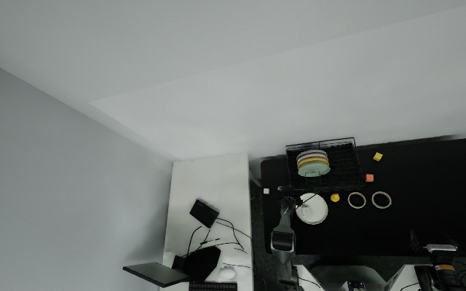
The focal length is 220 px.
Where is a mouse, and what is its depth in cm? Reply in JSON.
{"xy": [230, 273], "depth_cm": 123.5}
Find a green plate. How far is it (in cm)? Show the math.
Pixel: (317, 168)
Opposite edges: (298, 169), (329, 169)
Span in the image = 329 - 298 = 31 px
Actual span ≈ 18.3 cm
Depth = focal length · actual span / span in the image = 220 · 18.3 / 31 = 129.9 cm
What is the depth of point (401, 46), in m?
0.711
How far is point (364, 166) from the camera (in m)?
1.336
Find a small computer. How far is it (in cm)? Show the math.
Pixel: (202, 215)
Opposite edges: (199, 221), (208, 205)
Span in the image = √((208 - 199)² + (221 - 205)²) = 18 px
Actual span ≈ 11.3 cm
Depth = focal length · actual span / span in the image = 220 · 11.3 / 18 = 138.1 cm
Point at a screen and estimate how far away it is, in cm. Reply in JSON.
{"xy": [151, 272], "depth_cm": 111.3}
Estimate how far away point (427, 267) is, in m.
0.960
